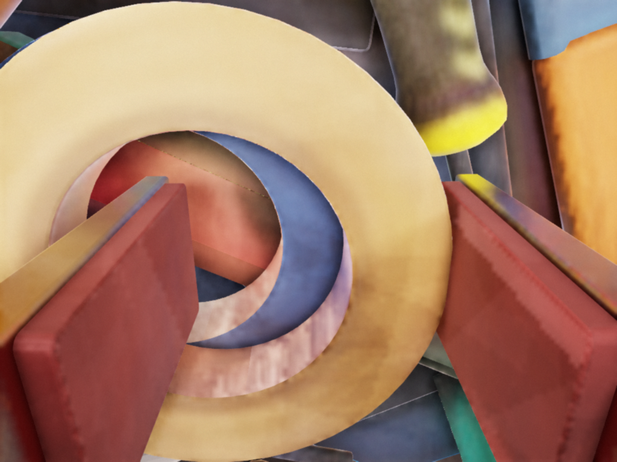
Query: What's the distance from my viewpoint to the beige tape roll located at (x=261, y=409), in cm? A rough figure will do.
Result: Maybe 8 centimeters.
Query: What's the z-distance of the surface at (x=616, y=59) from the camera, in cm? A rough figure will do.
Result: 9 centimeters from the camera.
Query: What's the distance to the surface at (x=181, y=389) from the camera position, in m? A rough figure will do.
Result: Around 0.08 meters.
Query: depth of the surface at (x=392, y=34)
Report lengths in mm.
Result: Around 79 millimeters.
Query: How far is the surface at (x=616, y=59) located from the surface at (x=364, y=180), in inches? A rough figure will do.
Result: The distance is about 3 inches.
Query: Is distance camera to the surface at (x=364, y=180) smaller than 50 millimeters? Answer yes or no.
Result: no
